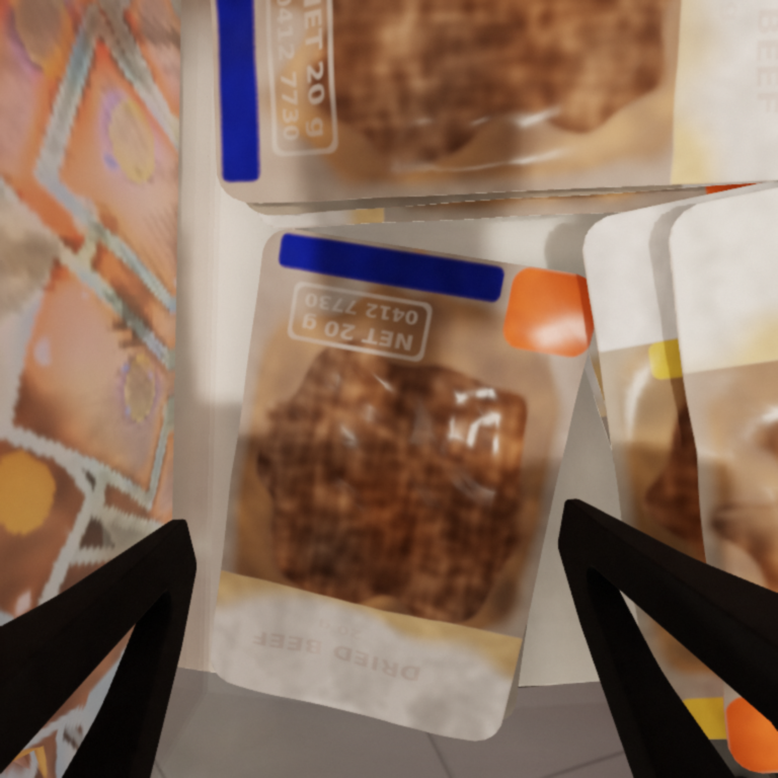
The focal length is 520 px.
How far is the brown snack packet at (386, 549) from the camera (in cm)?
13.5
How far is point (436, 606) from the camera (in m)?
0.130
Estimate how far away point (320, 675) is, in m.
0.140
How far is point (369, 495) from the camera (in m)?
0.129
